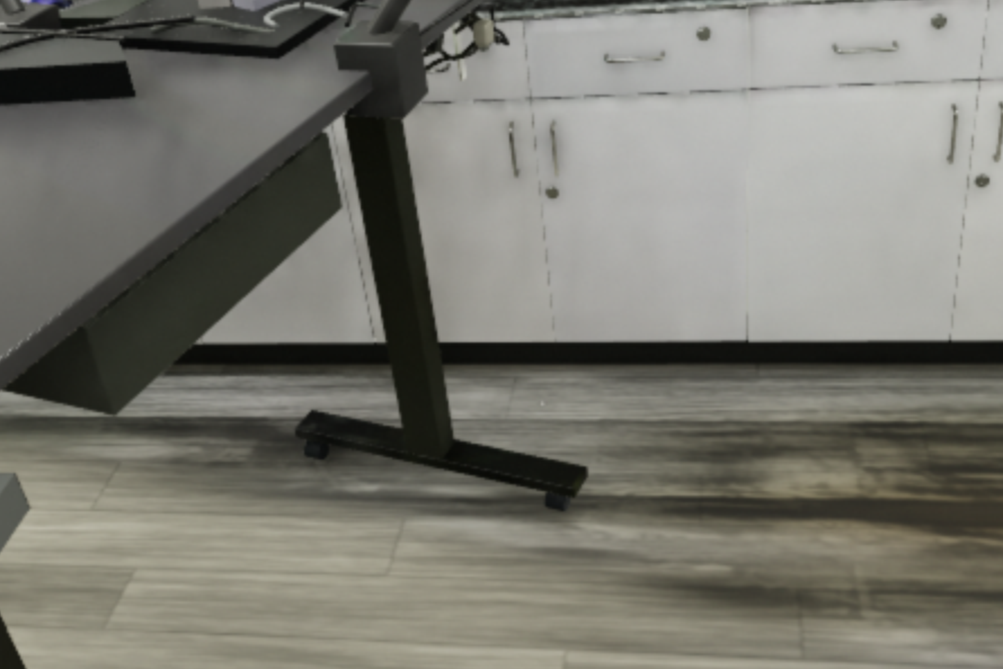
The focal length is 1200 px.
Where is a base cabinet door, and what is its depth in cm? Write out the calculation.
Position in the image: (850, 158)
Edge pixels: (748, 210), (964, 210)
Size in pixels = 964 - 748 = 216 px
True size ≈ 39.7 cm
Distance = focal length × true size / size in pixels = 1200 × 39.7 / 216 = 220.6 cm
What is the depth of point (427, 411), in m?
2.256
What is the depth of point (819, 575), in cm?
207.1
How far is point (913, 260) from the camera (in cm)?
232.1
